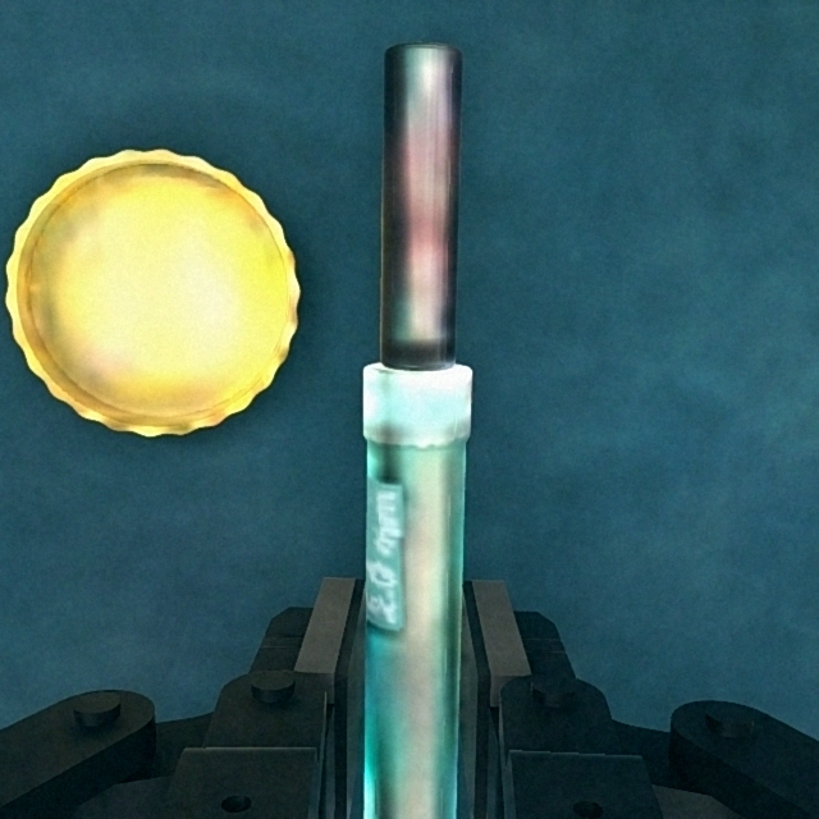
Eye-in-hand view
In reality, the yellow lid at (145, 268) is 4.8 cm wide.
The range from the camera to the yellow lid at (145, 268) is 17.0 cm.
